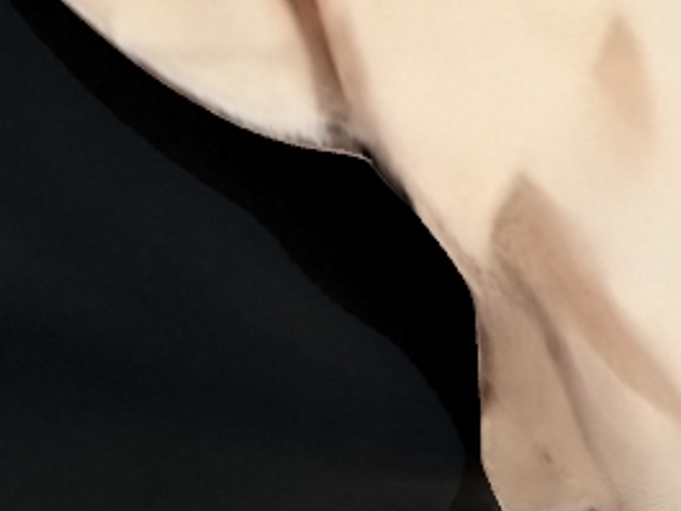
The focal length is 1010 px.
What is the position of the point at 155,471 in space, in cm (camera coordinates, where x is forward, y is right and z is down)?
(28.0, -5.1, 5.8)

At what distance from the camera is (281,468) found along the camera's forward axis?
30.1cm

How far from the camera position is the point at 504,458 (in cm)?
31.7

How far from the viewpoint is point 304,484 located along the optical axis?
1.026 ft

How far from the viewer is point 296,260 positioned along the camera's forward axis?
307 millimetres

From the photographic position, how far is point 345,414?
29.6cm

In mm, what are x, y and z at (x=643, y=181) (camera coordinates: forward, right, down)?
(230, 65, -17)

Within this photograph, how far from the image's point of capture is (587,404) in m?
0.271

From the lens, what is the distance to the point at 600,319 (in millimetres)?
245

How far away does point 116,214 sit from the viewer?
0.799 ft

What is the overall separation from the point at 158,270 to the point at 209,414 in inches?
1.70

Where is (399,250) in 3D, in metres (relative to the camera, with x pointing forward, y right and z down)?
(0.341, 0.019, -0.002)

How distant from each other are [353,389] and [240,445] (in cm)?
3.8

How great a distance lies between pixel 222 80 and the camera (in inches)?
8.90

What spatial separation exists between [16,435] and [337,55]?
12.4 centimetres
